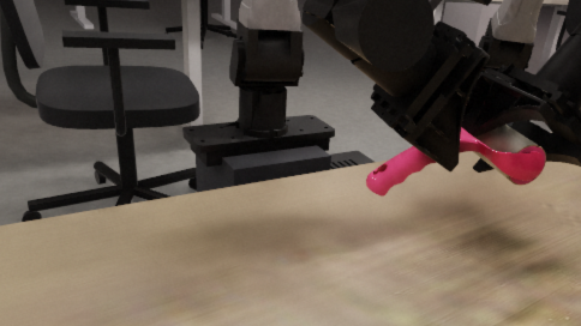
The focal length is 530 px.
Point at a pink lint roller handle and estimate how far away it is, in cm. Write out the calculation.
Location: (508, 162)
Edges: (459, 143), (541, 170)
Size in pixels = sqrt((541 - 459)^2 + (170 - 143)^2) = 86 px
True size ≈ 8.2 cm
Distance = focal length * true size / size in pixels = 530 * 8.2 / 86 = 50.5 cm
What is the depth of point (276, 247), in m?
0.506
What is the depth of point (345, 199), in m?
0.610
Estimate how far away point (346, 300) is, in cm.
44.8
